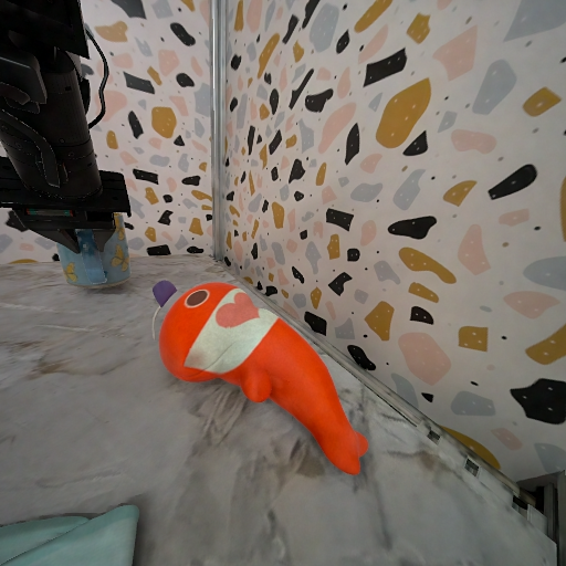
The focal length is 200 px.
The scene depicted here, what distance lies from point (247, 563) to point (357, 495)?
0.078 meters

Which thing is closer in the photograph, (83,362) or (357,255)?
(83,362)

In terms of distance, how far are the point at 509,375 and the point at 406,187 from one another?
0.734 feet

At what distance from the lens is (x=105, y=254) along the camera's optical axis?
0.314 meters

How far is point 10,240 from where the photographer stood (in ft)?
1.369

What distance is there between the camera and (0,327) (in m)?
0.243

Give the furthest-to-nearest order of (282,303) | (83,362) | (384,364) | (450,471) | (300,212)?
(282,303), (300,212), (384,364), (83,362), (450,471)

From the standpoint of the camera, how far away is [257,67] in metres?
0.433

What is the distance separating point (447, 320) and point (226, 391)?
0.254 meters

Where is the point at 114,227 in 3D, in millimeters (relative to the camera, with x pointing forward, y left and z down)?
(236, 197, -65)

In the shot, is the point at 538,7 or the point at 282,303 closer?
the point at 538,7

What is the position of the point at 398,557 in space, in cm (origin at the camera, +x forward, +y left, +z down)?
(11.7, -6.7, 16.0)

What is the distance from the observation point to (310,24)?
1.076 ft

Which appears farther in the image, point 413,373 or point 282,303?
point 282,303

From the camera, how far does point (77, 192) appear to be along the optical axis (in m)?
0.195

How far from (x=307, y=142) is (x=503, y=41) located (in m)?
0.238

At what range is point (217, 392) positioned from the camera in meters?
0.199

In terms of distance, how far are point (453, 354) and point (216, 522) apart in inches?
10.36

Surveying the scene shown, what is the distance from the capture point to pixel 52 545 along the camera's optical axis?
0.316 ft

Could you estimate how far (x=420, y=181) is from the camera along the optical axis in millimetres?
235

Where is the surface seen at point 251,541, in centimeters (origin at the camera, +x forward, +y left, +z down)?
(11.6, 1.8, 14.9)

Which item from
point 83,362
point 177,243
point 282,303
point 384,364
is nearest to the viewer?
point 83,362

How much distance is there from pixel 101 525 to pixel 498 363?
325 millimetres
